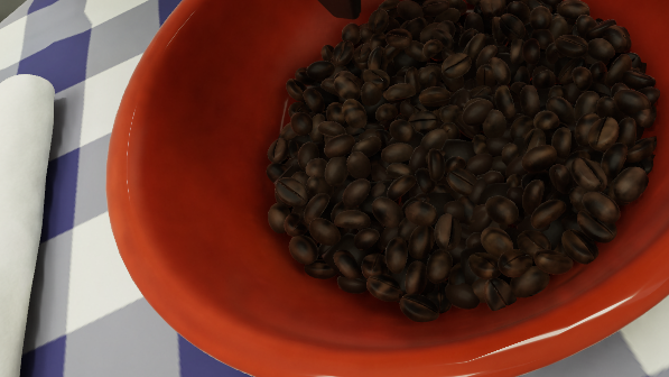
Distance from camera to the dark brown beans at (427, 209): does it exceed 270 millimetres? (Y/N)
N
Distance from camera to the spot at pixel (29, 208): does it exceed 500 millimetres? (Y/N)
N
Distance from camera to the spot at pixel (411, 215): does it exceed 300 millimetres? (Y/N)
N
Distance from camera to the spot at pixel (6, 304): does it exceed 100 millimetres? (Y/N)
Y
Distance from camera to the spot at pixel (565, 325): does it exceed 40 millimetres? (Y/N)
Y
Distance from camera to the spot at pixel (163, 145): does it exceed 300 millimetres? (Y/N)
N
What's the spatial distance between the spot at pixel (163, 145) and the dark brown beans at (427, 209)?
74 millimetres
